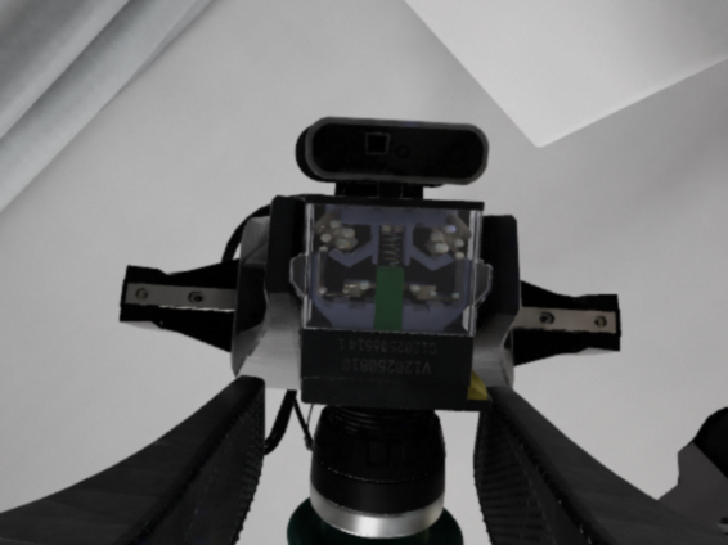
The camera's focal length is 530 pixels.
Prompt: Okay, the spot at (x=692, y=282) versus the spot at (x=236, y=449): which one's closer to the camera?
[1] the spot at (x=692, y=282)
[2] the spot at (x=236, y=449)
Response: [2] the spot at (x=236, y=449)

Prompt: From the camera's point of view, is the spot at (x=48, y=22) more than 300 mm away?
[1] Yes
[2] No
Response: [1] Yes

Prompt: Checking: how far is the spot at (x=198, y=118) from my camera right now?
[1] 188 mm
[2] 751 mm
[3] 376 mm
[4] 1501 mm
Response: [2] 751 mm

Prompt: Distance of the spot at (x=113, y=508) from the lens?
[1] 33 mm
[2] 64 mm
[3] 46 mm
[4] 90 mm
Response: [2] 64 mm

